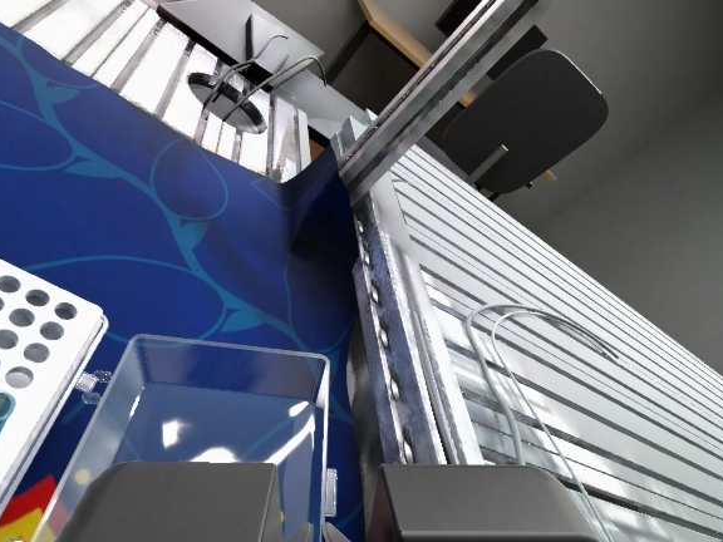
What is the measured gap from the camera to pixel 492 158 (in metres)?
1.97

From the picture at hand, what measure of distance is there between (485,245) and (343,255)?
0.24 metres

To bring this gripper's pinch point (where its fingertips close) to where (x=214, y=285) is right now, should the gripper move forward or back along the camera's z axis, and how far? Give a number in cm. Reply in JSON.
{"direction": "forward", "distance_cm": 16.4}

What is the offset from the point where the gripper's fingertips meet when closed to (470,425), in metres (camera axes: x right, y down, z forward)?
(0.079, 0.007, 0.132)

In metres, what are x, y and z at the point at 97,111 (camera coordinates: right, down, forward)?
(-0.211, -0.128, 0.343)

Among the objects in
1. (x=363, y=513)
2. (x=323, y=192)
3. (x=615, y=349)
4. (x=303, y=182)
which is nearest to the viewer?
(x=363, y=513)

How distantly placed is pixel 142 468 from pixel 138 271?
255 millimetres

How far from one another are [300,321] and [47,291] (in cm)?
20.2

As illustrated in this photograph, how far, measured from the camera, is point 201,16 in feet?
1.95

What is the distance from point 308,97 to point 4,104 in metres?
0.54

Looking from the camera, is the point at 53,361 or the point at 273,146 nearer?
the point at 53,361

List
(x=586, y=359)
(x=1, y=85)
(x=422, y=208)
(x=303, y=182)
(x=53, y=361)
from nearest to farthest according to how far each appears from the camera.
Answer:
(x=53, y=361)
(x=1, y=85)
(x=303, y=182)
(x=422, y=208)
(x=586, y=359)

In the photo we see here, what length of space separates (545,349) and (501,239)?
211mm

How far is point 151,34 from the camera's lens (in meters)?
0.52

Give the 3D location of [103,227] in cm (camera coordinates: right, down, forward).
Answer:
(-16.5, -2.8, 27.5)

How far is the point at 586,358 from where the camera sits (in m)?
0.54

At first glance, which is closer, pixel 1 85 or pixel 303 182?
pixel 1 85

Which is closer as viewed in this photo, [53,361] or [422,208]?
[53,361]

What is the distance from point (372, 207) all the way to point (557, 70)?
5.526 feet

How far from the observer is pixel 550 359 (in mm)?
453

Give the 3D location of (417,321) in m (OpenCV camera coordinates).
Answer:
(0.037, 0.035, 0.316)

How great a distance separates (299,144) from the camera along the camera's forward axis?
1.900ft

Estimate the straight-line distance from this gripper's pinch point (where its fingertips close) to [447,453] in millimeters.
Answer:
113

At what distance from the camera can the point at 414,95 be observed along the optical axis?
357 mm

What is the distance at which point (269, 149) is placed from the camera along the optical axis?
533 millimetres

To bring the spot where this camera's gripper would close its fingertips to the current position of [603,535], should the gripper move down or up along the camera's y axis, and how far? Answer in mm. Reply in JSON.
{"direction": "down", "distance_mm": 83}

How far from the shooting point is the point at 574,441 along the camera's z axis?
1.279 ft
